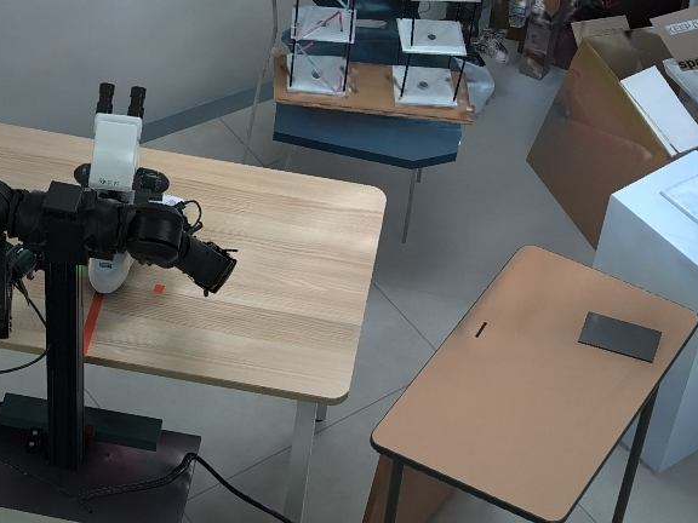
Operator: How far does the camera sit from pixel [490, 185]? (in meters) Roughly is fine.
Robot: Its depth is about 5.9 metres.
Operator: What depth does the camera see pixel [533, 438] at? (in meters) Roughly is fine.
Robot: That's 4.4 metres.
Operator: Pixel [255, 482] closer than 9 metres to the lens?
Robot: yes
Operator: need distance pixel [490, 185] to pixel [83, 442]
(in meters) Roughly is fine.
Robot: 1.8 metres or so.
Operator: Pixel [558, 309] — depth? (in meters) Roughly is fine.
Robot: Roughly 4.6 metres from the viewpoint.
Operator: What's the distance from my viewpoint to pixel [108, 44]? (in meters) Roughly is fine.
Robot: About 5.6 metres.
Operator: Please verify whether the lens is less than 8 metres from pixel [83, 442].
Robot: yes
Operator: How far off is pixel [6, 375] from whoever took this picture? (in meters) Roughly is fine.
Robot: It's 5.3 metres away.
